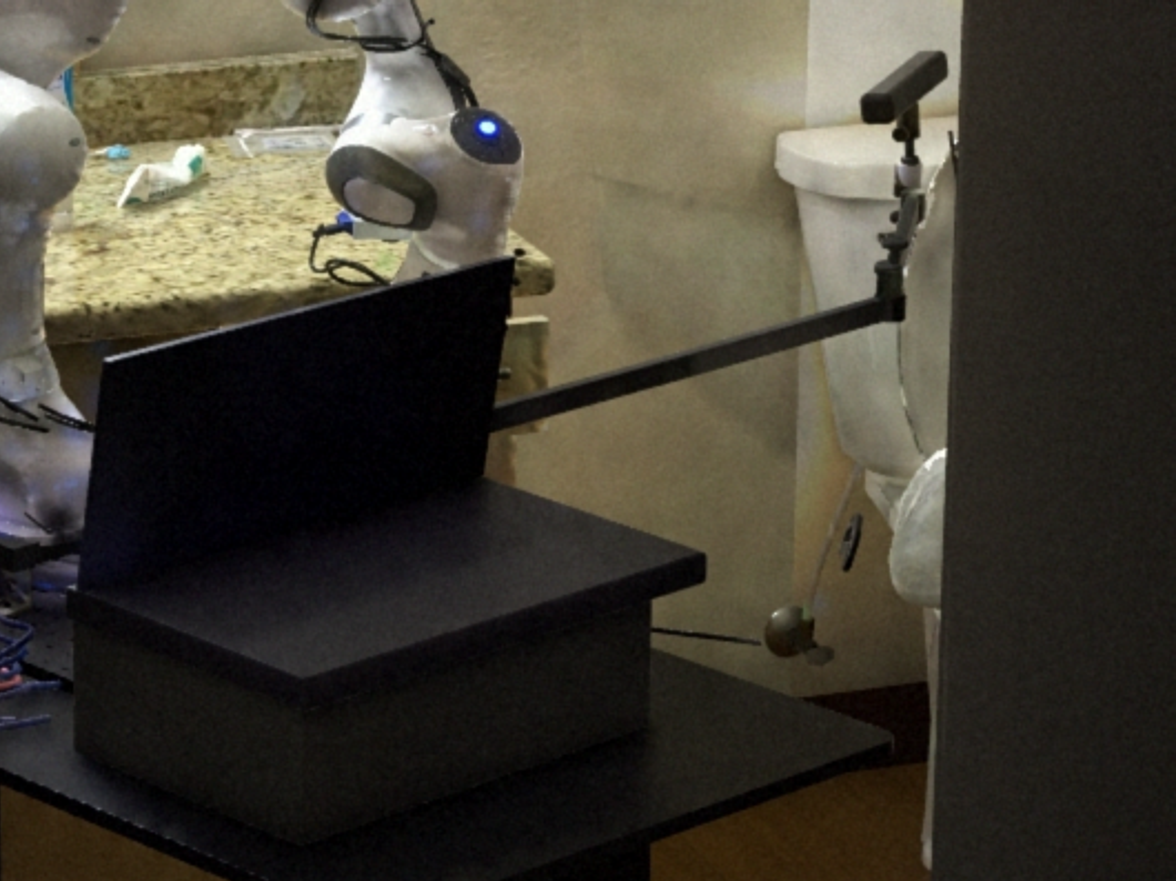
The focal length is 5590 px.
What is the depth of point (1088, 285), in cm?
350.8
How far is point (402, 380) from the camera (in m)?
4.65
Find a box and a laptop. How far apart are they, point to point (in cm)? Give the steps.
Box: at (409, 762), depth ~ 441.7 cm
Laptop: at (234, 491), depth ~ 455.9 cm
Difference in the image plane ~ 25.7 cm
Depth difference = 455.9 - 441.7 = 14.2 cm
Straight-line distance = sqrt(difference in the image plane**2 + depth difference**2) = sqrt(25.7**2 + 14.2**2) = 29.4 cm
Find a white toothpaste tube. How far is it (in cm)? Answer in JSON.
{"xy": [156, 183], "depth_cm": 570.2}
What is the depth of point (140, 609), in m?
4.45
